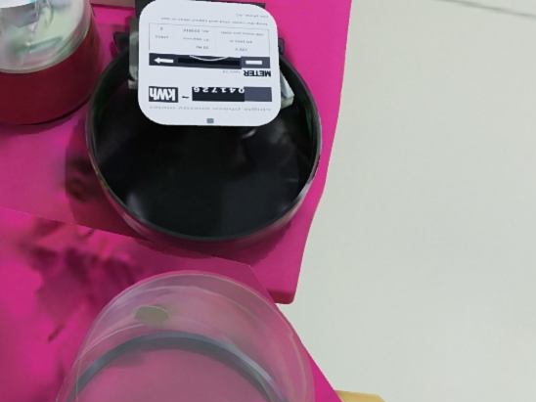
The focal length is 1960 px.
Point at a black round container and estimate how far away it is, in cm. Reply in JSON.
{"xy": [193, 102], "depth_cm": 134.4}
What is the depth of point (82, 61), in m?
1.431
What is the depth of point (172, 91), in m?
1.347
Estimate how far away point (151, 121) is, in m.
1.470
